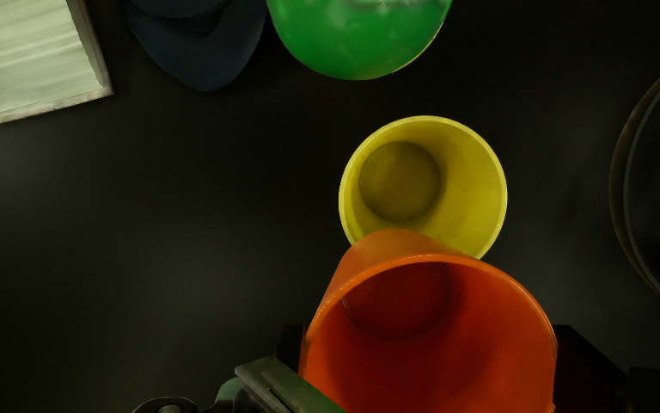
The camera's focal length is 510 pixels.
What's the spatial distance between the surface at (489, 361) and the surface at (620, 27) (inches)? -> 9.1 inches.
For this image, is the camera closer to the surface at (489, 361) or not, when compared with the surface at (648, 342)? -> Yes.
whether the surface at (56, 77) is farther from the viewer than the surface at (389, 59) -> Yes.
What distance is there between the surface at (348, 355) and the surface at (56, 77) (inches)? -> 8.9 inches.
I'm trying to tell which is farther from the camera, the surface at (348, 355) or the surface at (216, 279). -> The surface at (216, 279).
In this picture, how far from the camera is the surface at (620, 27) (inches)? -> 11.8 inches.
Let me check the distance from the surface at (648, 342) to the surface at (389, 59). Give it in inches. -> 10.7 inches.
